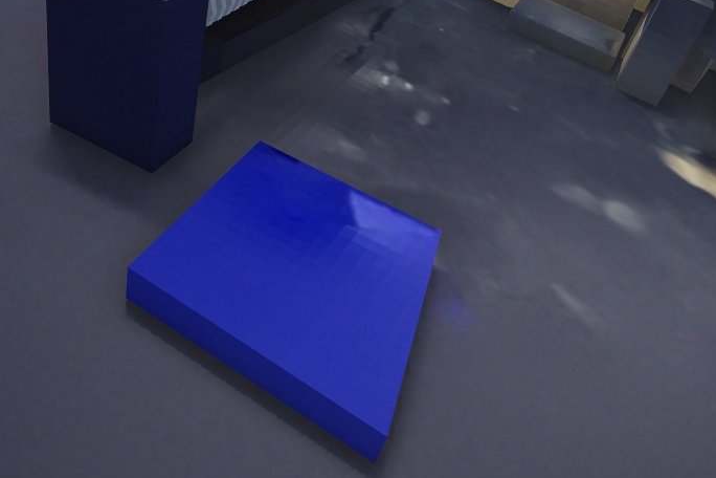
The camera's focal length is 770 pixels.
[request] Grasp planning: width of the flat blue block seen at (292, 236) in inches?
[reply] 2.0 inches
[request] What's the camera's distance to the flat blue block seen at (292, 236) in inches?
[reply] 5.9 inches
